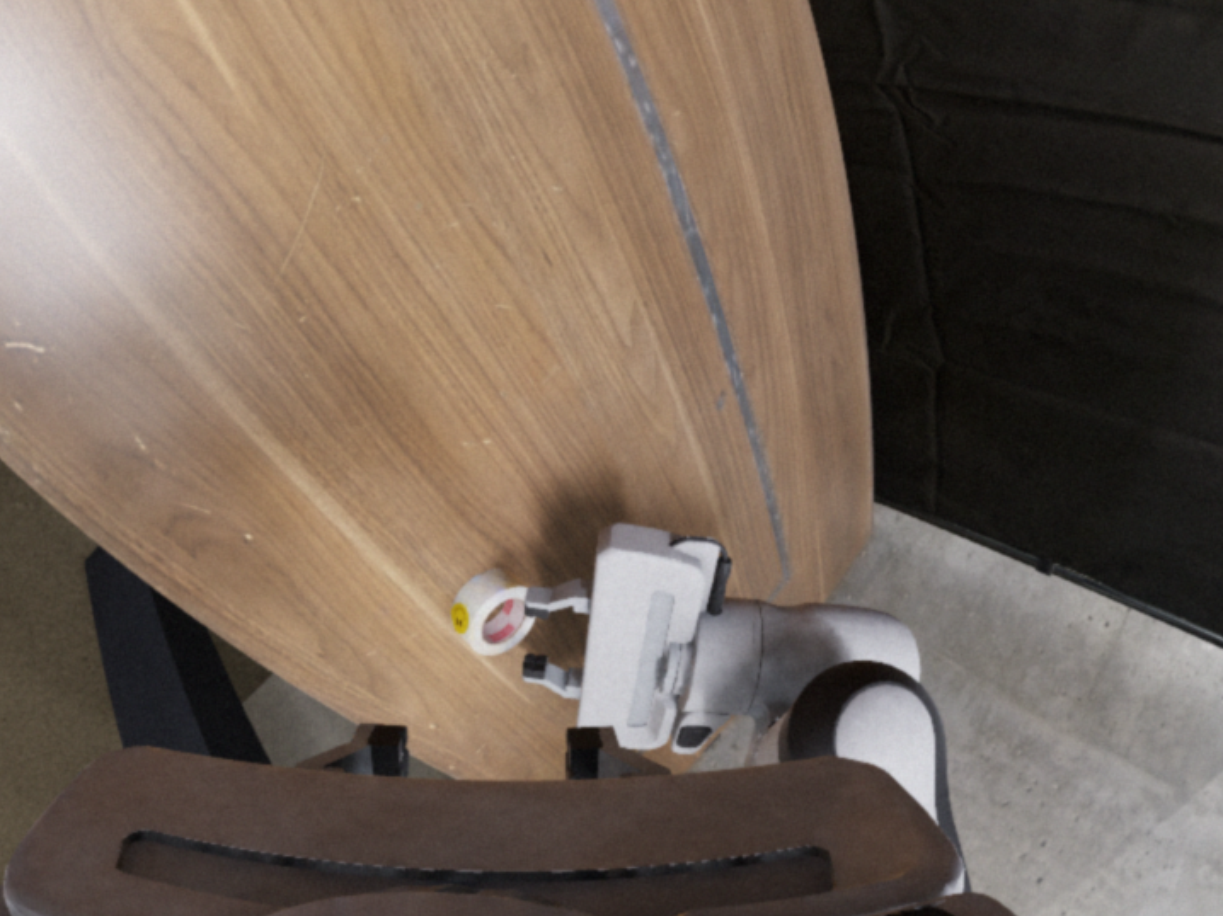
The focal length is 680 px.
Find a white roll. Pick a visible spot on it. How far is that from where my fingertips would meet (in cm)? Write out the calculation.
Where the fingertips would meet: at (486, 745), depth ≈ 19.7 cm
White roll: at (508, 625), depth ≈ 53.6 cm
Forward = object depth − fingertip depth = 53.6 − 19.7 = 33.9 cm
Right of the fingertips ≈ 0.3 cm
Down from the fingertips ≈ 6.6 cm
Distance = √(forward² + right² + down²) = √(33.9² + 0.3² + 6.6²) = 34.5 cm
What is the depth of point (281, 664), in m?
0.434
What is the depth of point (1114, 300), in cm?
49.8
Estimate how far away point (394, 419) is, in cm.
42.4
